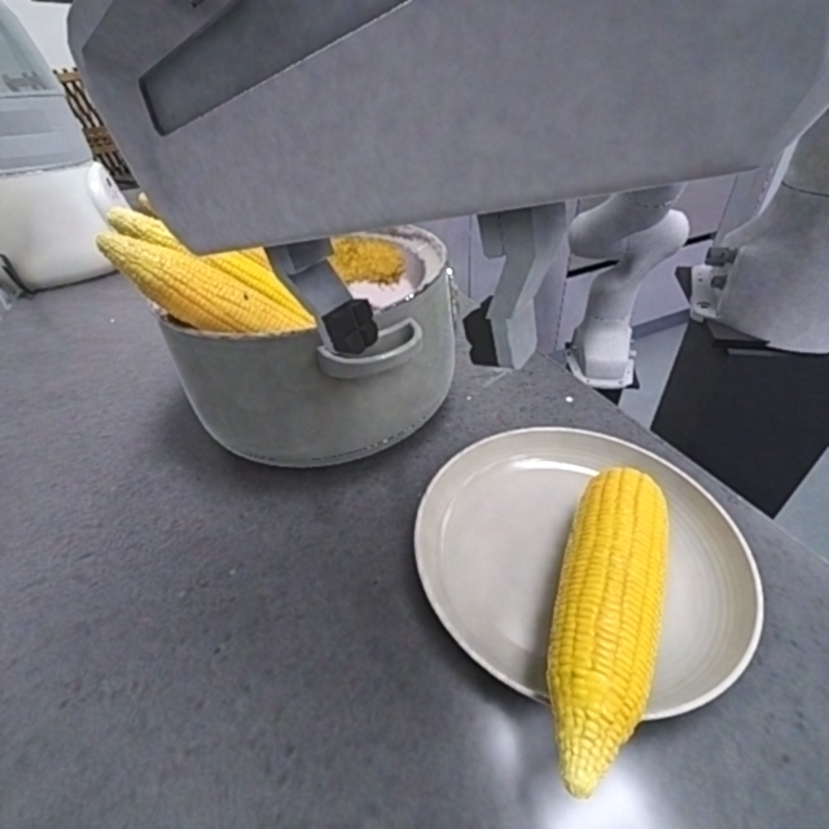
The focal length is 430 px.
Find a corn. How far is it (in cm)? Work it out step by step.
Position in the image: (159, 283)
Endpoints: (185, 321), (211, 268)
Span in the image = √((211 - 185)² + (321 - 268)²) = 59 px
Actual span ≈ 4.3 cm
Depth = focal length × actual span / span in the image = 430 × 4.3 / 59 = 31.3 cm
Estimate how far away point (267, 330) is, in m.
0.33
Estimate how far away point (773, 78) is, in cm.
6.0
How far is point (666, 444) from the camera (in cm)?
36.0
